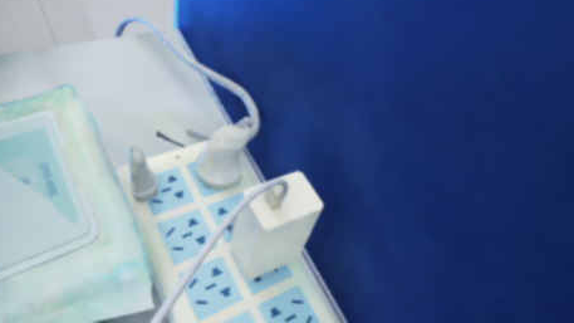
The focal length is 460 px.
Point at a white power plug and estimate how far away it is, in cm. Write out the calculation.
Position in the image: (216, 156)
Opposite edges: (214, 189), (228, 125)
Span in pixels = sqrt((228 - 214)**2 + (189 - 125)**2) = 66 px
Actual span ~ 5.0 cm
Depth = focal length * actual span / span in pixels = 460 * 5.0 / 66 = 34.8 cm
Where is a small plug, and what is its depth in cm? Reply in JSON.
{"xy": [138, 166], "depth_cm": 31.3}
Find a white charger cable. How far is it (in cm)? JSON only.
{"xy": [284, 182], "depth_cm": 24.1}
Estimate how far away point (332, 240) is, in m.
0.326
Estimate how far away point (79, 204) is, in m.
0.305
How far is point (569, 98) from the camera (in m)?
0.155
